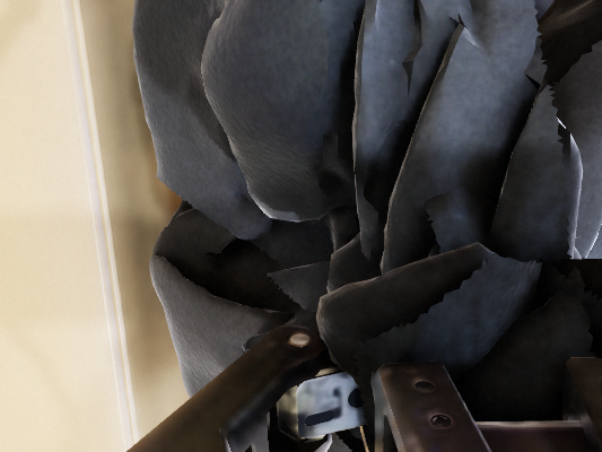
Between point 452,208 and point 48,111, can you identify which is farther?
point 48,111

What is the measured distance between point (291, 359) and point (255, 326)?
0.07 m

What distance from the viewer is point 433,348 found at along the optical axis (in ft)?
0.33

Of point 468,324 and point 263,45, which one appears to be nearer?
point 468,324

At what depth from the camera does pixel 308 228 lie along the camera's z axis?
18.9 cm

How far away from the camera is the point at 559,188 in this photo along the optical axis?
11.1 cm

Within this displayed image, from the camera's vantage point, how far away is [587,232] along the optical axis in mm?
175

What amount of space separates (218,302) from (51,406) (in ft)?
0.46

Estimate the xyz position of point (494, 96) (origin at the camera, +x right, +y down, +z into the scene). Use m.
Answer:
(0.039, -0.026, 0.116)

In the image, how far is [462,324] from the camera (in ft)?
0.33

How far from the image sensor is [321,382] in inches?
4.61

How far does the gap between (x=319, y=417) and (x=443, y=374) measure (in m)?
0.03

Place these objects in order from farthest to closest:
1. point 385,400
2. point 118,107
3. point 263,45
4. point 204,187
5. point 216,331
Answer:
point 118,107 → point 204,187 → point 216,331 → point 263,45 → point 385,400

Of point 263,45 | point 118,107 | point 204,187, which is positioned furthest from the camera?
point 118,107

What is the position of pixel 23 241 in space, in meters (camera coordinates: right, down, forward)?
(-0.120, 0.007, 0.250)

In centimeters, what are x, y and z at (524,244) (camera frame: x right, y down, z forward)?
(4.4, 0.4, 11.2)

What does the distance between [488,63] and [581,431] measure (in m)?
0.07

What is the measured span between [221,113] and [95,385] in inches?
7.04

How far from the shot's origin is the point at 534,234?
112 millimetres

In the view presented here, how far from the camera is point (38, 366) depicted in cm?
27.0

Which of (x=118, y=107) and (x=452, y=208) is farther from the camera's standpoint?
(x=118, y=107)

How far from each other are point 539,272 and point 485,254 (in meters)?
0.02

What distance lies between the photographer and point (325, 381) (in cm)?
11.7
